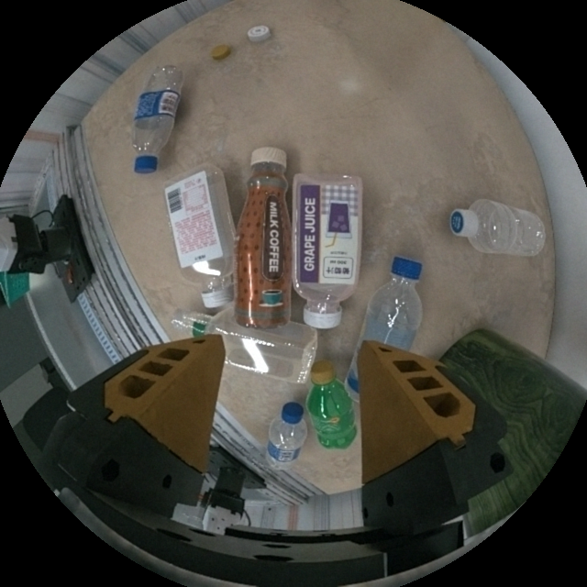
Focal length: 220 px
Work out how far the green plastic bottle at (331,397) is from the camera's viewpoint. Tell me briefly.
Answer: The camera sees the green plastic bottle at (331,397) at a depth of 23.0 cm.
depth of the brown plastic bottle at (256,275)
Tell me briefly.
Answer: From the lens, the brown plastic bottle at (256,275) is about 18.3 cm away.
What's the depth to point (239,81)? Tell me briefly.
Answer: The camera sees point (239,81) at a depth of 17.2 cm.
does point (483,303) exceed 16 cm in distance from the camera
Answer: Yes.
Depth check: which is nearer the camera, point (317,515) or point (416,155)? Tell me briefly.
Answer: Of point (317,515) and point (416,155), the shallower in depth is point (416,155).
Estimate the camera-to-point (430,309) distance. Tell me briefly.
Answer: From the lens, point (430,309) is about 24.1 cm away.
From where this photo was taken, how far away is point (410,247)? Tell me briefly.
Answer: Point (410,247) sits 22.1 cm from the camera.
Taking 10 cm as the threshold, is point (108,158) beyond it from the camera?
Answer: Yes.
